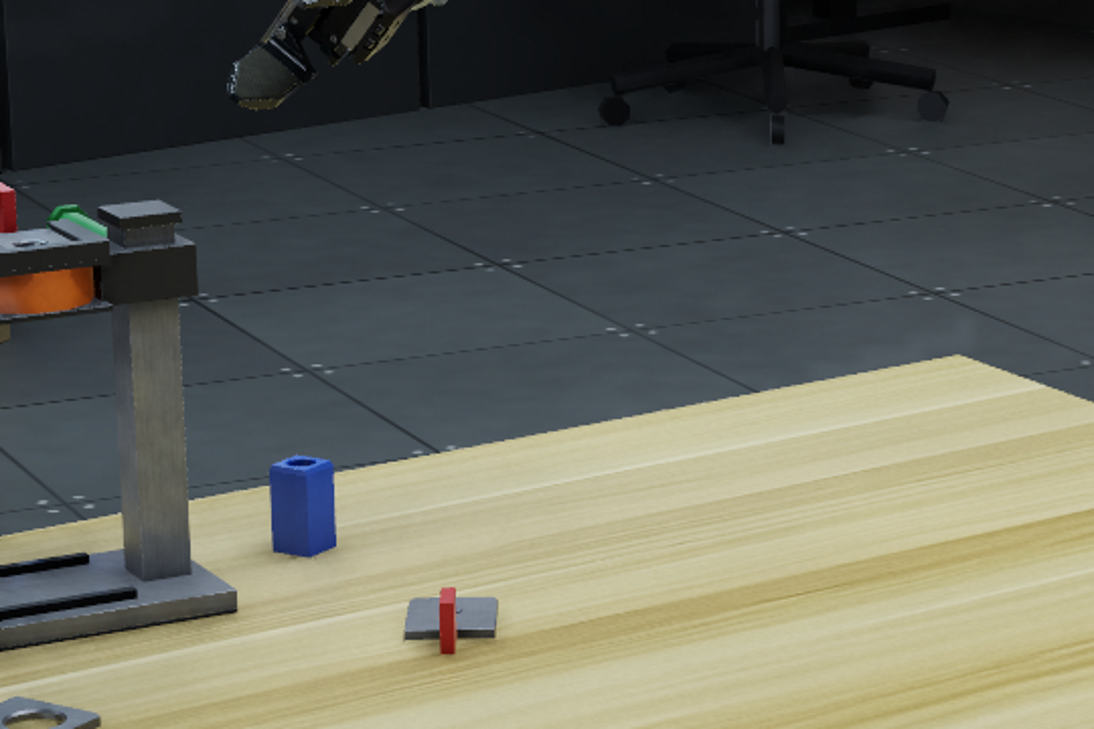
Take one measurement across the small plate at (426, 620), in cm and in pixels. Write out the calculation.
Physical size ≈ 3.3 cm
Edges: (447, 653), (454, 587)
Size in the image = √((454 - 447)² + (653 - 587)²) = 66 px
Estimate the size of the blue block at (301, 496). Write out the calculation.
Physical size ≈ 5.3 cm
Edges: (300, 455), (304, 556)
Size in the image = √((304 - 300)² + (556 - 455)²) = 101 px
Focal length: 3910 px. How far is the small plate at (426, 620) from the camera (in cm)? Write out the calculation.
Distance = focal length · physical size / size in the image = 3910 · 3.3 / 66 = 195.5 cm
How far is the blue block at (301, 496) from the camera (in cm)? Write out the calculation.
Distance = focal length · physical size / size in the image = 3910 · 5.3 / 101 = 205.2 cm
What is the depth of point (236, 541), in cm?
205.6
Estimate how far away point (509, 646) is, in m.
1.877
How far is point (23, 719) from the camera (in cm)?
178.0
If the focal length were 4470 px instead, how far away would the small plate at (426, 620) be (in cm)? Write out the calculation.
Distance = focal length · physical size / size in the image = 4470 · 3.3 / 66 = 223.5 cm
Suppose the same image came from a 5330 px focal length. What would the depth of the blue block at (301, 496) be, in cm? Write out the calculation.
Distance = focal length · physical size / size in the image = 5330 · 5.3 / 101 = 279.7 cm
